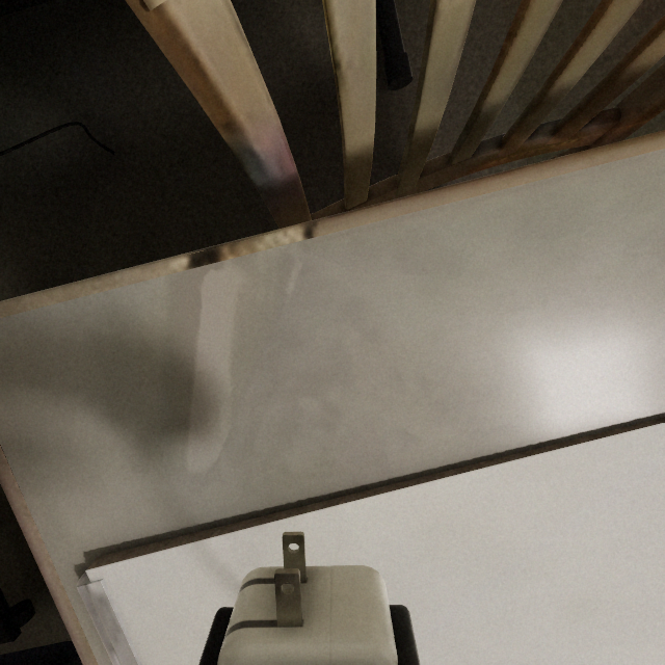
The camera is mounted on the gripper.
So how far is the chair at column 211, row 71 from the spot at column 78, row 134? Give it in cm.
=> 100.2
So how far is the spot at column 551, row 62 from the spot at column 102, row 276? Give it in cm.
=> 111.7
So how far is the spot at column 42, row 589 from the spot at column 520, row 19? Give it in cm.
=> 171.7
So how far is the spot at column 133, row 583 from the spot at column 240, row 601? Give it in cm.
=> 17.3
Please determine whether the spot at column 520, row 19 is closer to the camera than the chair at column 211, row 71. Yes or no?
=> no
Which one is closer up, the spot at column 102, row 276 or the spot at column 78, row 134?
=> spot at column 102, row 276
